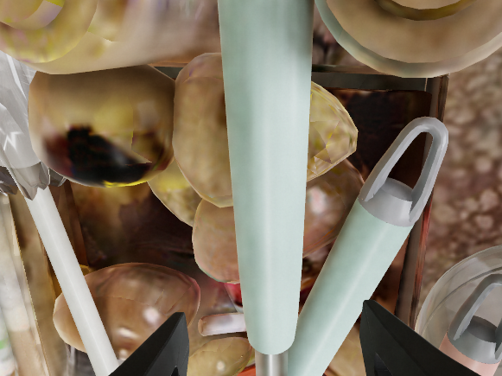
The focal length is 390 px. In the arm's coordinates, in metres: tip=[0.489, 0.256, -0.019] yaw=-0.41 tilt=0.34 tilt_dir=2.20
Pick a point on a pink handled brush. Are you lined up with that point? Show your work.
Pink handled brush: at (460, 337)
Going straight down, the gripper lands at: (299, 267)
Gap right in the picture ≈ 0.069 m
Gap up in the picture ≈ -0.054 m
Picture right, in the arm's axes = (cos(yaw), sin(yaw)) = (cos(-0.41), sin(-0.41)) = (0.917, -0.399)
Picture up, in the arm's axes = (-sin(yaw), cos(yaw)) = (0.399, 0.917)
Move = gap right × picture right + gap up × picture up = 0.069 × (0.917, -0.399) + (-0.054) × (0.399, 0.917) = (0.042, -0.077) m
Goal = tip + move = (0.489, 0.256) + (0.042, -0.077) = (0.531, 0.179) m
Length of the move = √(0.042² + (-0.077)²) = 0.088 m
Lined up (within 0.02 m)? 0.088 ≥ 0.02, so no
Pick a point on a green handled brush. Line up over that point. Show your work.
Green handled brush: at (274, 230)
Going straight down, the gripper lands at: (299, 267)
Gap right in the picture ≈ -0.005 m
Gap up in the picture ≈ 0.020 m
Picture right, in the arm's axes = (cos(yaw), sin(yaw)) = (cos(-0.41), sin(-0.41)) = (0.917, -0.399)
Picture up, in the arm's axes = (-sin(yaw), cos(yaw)) = (0.399, 0.917)
Move = gap right × picture right + gap up × picture up = -0.005 × (0.917, -0.399) + 0.020 × (0.399, 0.917) = (0.003, 0.020) m
Goal = tip + move = (0.489, 0.256) + (0.003, 0.020) = (0.492, 0.276) m
Length of the move = √(0.003² + 0.020²) = 0.02022 m
Lined up to begin with (within 0.02 m)? 0.02022 ≥ 0.02, so no
